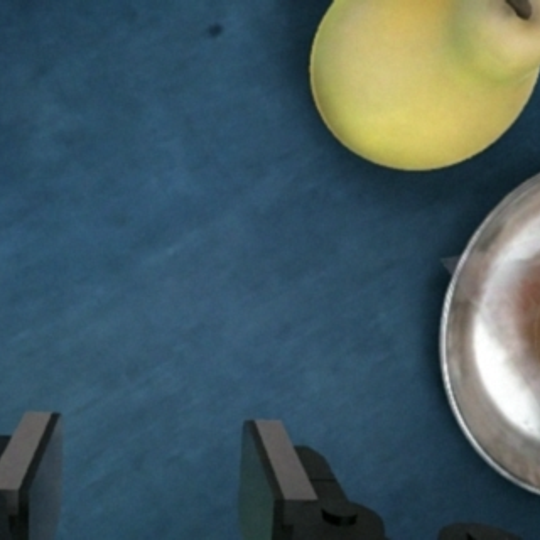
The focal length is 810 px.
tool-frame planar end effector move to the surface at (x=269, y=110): 1.7 inches to the right, 2.8 inches up
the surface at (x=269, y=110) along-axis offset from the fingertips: 6.4 inches
